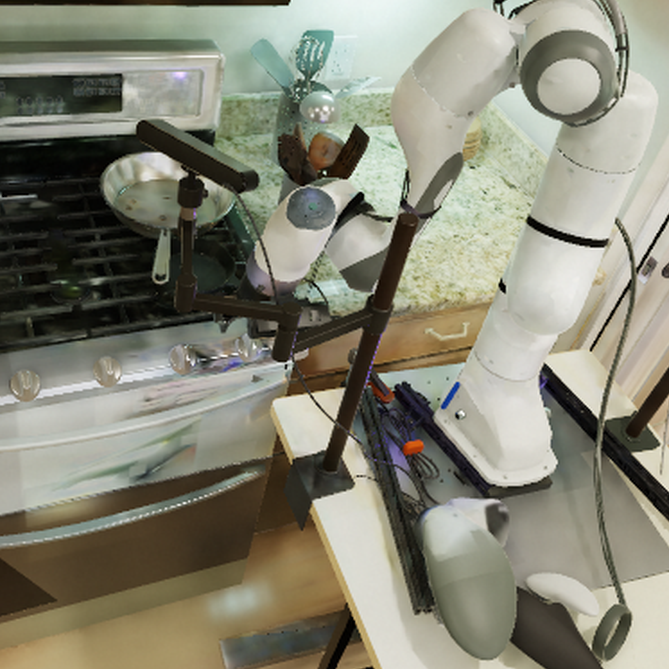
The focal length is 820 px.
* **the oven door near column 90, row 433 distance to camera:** 1.32 meters.
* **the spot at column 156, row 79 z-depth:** 1.60 meters.
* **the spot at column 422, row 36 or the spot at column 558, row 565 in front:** The spot at column 558, row 565.
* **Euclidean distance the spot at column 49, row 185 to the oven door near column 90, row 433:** 0.60 meters.
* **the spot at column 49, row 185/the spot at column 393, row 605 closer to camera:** The spot at column 393, row 605.
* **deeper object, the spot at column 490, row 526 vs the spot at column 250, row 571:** The spot at column 250, row 571.
